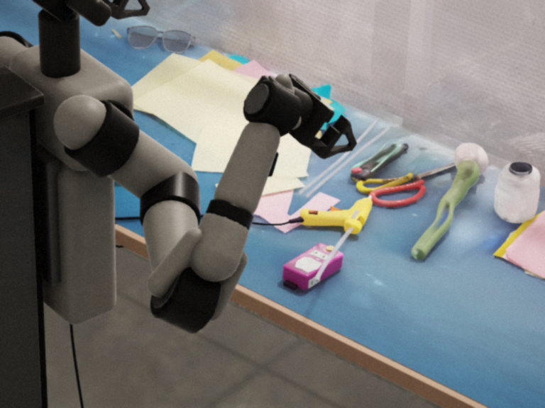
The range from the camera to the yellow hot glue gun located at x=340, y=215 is 3.44 meters.
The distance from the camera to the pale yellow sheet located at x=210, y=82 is 3.85 meters.
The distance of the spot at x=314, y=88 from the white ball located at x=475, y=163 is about 0.42 meters.
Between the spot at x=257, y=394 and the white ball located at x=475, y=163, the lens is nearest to the white ball located at x=475, y=163.
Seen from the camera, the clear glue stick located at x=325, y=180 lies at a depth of 3.57 meters.
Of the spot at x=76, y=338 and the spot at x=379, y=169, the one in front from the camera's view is the spot at x=379, y=169.
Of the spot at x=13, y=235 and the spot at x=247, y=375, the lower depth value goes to the spot at x=13, y=235.
